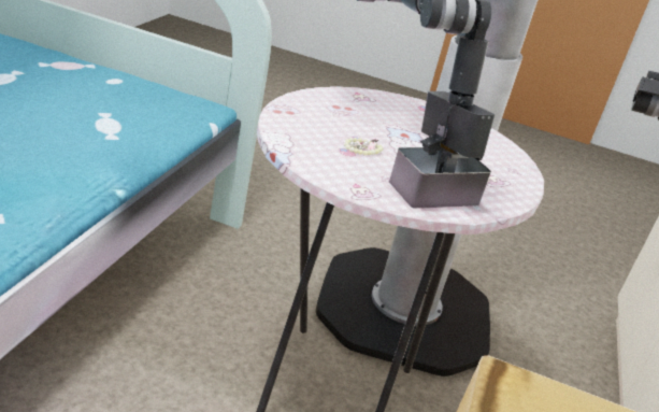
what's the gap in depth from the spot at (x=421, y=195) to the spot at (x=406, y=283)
0.80 metres
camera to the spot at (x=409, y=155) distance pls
1.30 metres
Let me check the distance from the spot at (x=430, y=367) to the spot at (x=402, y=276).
0.26 metres
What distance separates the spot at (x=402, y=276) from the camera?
2.03 metres
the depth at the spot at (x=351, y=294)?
2.14 metres
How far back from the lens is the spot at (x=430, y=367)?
1.94 metres
